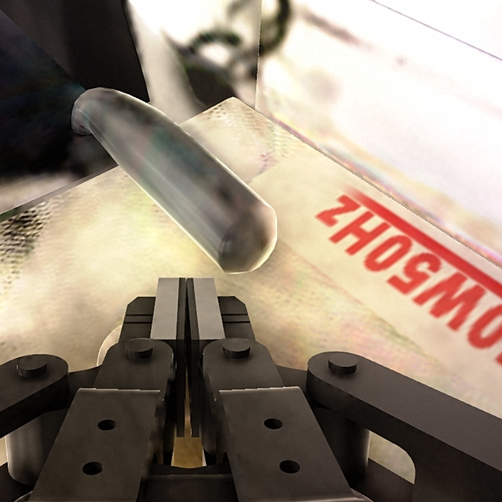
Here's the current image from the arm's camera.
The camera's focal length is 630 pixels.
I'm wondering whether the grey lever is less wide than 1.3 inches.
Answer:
yes
